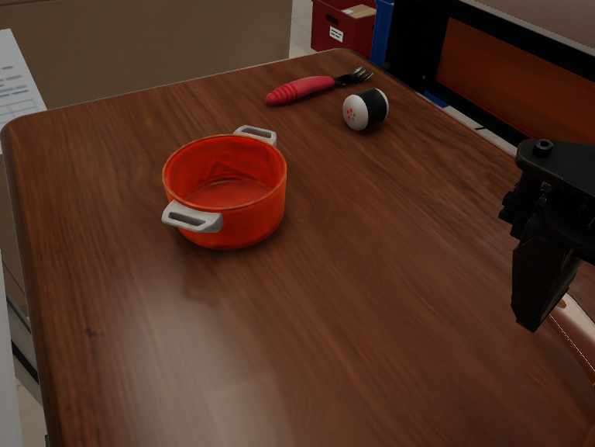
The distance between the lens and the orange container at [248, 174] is 0.353 m.
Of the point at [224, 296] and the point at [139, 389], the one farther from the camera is the point at [224, 296].
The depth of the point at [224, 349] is 0.250 m.
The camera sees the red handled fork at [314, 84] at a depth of 0.456 m.
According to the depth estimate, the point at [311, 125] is 0.424 m from the camera.
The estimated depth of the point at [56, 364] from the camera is 0.241 m.
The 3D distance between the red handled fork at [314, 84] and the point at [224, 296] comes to 0.270 m.
